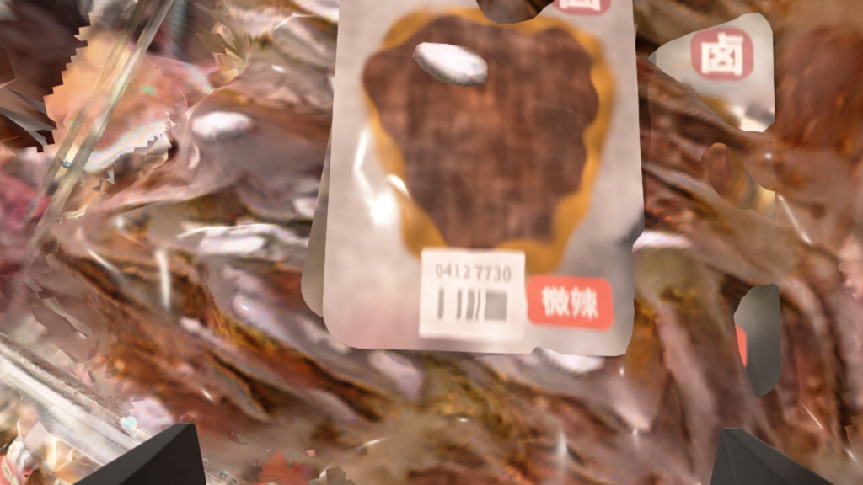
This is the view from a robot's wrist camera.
gripper line-up move for the snack packet at pixel (410, 257) = 1.0 cm left, 0.2 cm up
the surface at (465, 199) sideways distance from gripper = 0.2 cm right
sideways alignment to the surface at (842, 206) = 9.4 cm right
the snack packet at pixel (410, 257) approach depth from fingertips = 6.4 cm
